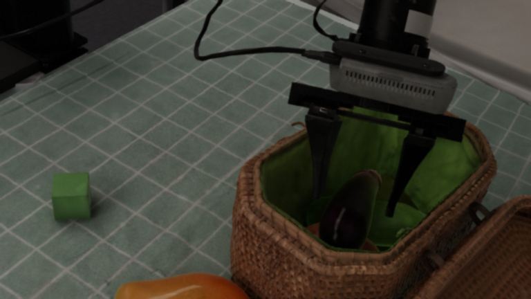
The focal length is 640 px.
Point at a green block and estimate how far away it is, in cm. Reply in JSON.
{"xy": [69, 203], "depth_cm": 63.0}
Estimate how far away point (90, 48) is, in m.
2.22
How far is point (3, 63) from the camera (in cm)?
81.5
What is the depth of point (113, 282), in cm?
59.2
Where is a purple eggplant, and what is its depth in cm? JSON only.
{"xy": [358, 194], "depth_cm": 55.9}
